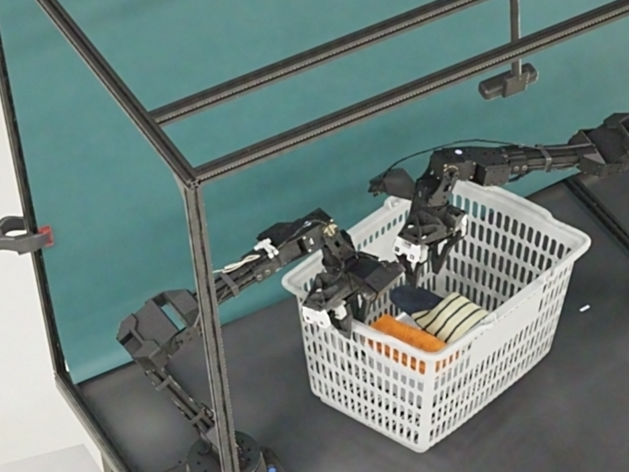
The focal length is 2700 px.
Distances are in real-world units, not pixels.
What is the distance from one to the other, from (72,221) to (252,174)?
340 mm

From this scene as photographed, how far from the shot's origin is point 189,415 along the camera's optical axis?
4.314 meters

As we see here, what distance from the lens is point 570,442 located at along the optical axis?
4.560 metres

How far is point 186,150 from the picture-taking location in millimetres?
4569

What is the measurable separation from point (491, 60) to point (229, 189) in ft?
3.436

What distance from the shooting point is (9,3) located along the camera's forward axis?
165.65 inches

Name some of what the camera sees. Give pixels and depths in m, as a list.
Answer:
- grey shopping basket (482,346): 4.436 m

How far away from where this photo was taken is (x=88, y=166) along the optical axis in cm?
448.6

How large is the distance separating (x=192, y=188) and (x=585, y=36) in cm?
147.4

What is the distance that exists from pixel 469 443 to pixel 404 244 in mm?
399

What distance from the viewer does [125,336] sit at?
4194 millimetres

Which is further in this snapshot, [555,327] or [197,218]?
[555,327]

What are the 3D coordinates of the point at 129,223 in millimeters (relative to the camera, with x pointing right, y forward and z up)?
(-315, 4607, 21)

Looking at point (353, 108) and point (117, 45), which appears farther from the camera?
point (117, 45)

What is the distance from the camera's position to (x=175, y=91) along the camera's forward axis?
14.704 feet

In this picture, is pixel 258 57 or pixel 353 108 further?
pixel 258 57

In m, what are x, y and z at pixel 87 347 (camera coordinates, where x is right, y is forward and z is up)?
(-0.396, 4.713, -0.195)

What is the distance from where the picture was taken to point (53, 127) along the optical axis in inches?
173.17
